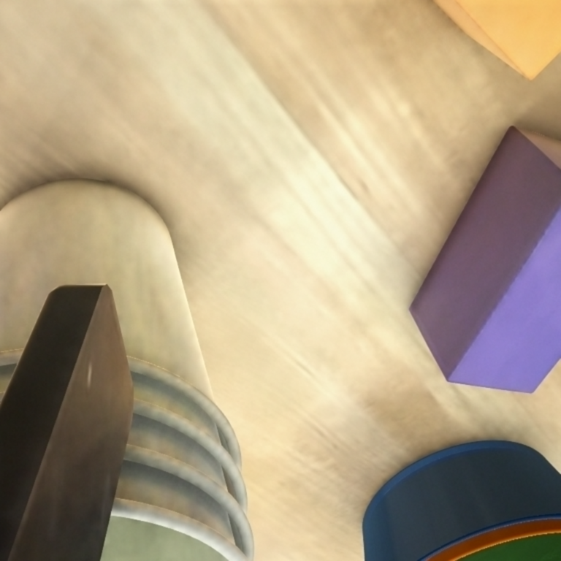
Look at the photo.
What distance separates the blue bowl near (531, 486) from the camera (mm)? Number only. 274
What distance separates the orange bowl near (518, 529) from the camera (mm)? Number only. 253
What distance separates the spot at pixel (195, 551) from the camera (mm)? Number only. 150
